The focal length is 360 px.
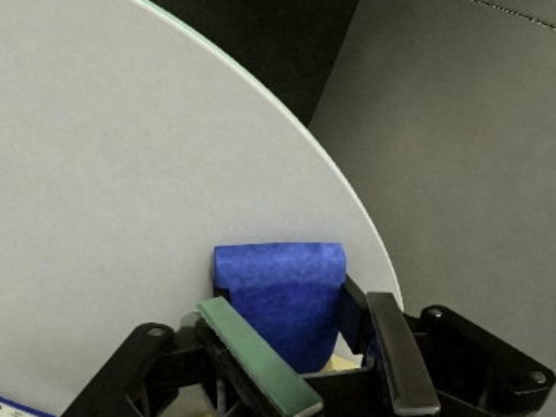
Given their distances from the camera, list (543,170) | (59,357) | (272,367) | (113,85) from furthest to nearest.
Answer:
1. (543,170)
2. (59,357)
3. (113,85)
4. (272,367)

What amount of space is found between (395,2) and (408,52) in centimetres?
19.4

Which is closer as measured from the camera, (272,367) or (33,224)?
(272,367)

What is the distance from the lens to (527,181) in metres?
0.46

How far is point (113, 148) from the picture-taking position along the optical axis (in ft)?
0.38

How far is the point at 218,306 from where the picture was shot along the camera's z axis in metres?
0.11

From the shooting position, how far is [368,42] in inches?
38.26

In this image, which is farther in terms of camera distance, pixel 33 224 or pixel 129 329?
pixel 129 329

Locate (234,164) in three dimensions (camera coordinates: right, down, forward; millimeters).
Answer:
(-15, -15, 127)

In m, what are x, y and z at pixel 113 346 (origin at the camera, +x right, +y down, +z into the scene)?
(-0.095, 0.082, 0.187)

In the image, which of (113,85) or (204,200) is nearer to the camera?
(113,85)

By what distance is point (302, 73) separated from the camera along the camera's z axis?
3.883 ft

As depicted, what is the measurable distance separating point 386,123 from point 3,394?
0.89 meters

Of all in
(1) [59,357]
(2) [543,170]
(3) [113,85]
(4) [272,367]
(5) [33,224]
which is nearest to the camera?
(4) [272,367]

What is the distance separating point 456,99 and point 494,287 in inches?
13.91

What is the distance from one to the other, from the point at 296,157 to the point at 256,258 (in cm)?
4.4

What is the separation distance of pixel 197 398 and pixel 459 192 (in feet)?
1.81

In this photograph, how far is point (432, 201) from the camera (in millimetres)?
662

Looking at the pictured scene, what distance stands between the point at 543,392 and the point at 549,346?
0.43 meters

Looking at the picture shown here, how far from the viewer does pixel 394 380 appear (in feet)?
0.26

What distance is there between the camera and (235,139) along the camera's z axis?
0.12 metres

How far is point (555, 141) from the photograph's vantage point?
0.42 meters

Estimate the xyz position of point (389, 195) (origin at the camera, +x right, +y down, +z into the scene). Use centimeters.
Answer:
(25.2, -2.9, 79.5)
